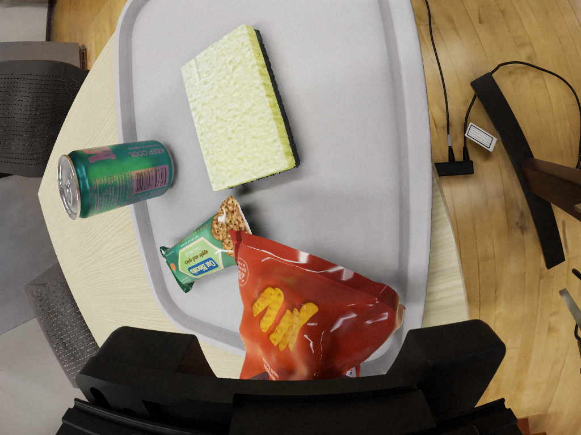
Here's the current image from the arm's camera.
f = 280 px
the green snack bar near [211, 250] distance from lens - 22.4 centimeters.
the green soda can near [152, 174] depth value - 22.7 centimeters.
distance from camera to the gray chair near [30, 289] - 68.3 centimeters.
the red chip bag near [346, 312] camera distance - 12.2 centimeters.
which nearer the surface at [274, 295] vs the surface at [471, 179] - The surface at [274, 295].
